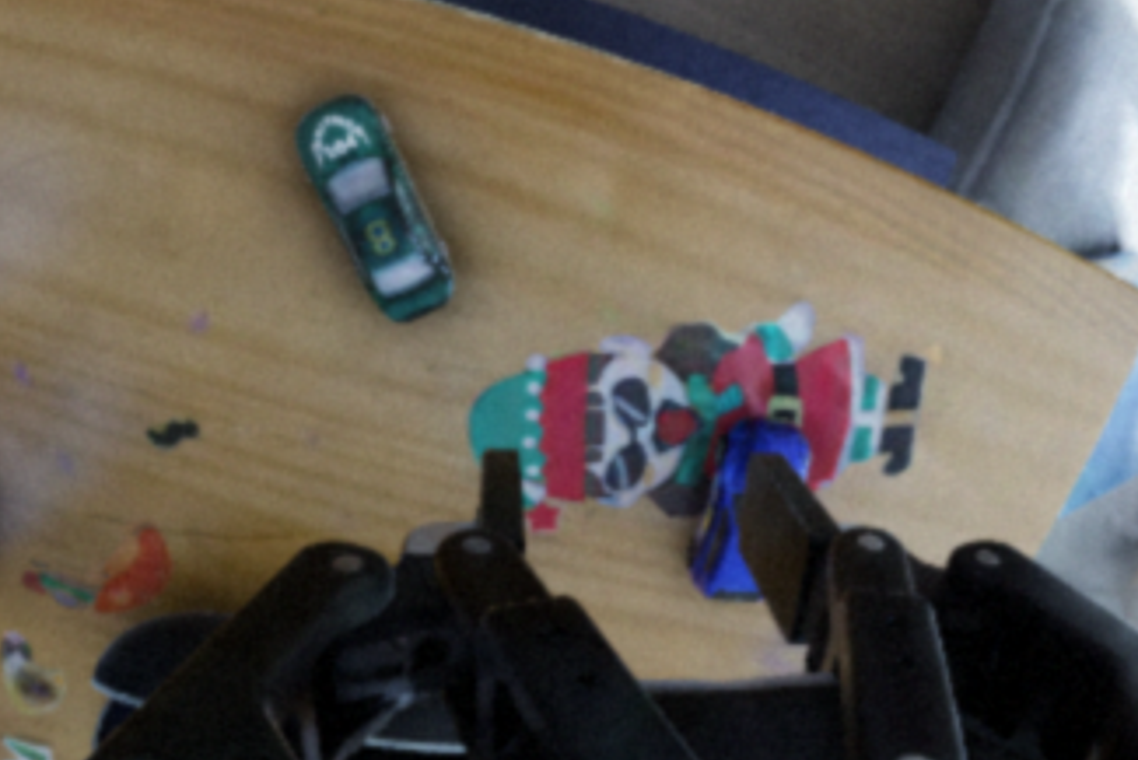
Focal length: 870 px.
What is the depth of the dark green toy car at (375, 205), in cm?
26.7
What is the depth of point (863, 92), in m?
1.127
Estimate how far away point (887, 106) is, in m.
1.133
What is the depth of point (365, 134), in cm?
24.7
